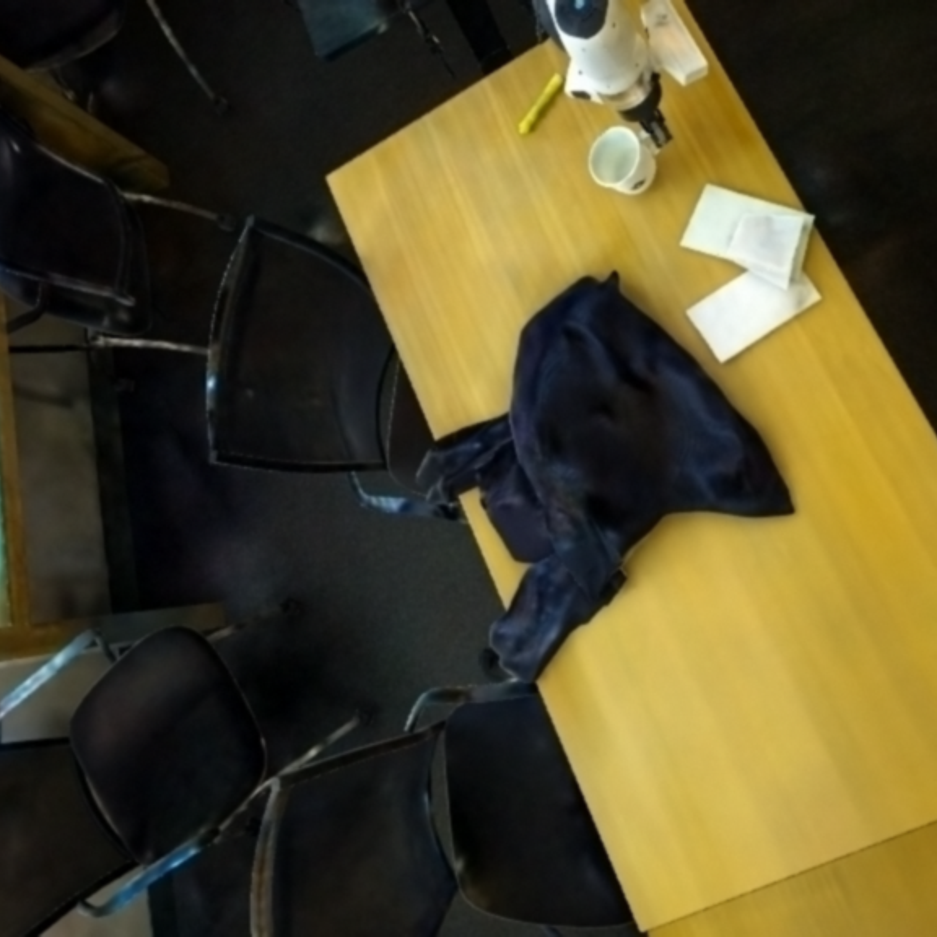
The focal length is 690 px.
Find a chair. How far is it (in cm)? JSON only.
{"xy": [183, 760], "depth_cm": 161.6}
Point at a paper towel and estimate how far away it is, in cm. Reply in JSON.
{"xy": [773, 239], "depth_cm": 113.4}
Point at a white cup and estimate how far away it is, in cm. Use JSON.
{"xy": [607, 163], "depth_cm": 119.8}
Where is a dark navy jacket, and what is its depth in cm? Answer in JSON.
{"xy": [601, 371], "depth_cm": 115.4}
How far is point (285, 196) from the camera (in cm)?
230.7
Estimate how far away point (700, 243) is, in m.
1.189
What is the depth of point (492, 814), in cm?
143.8
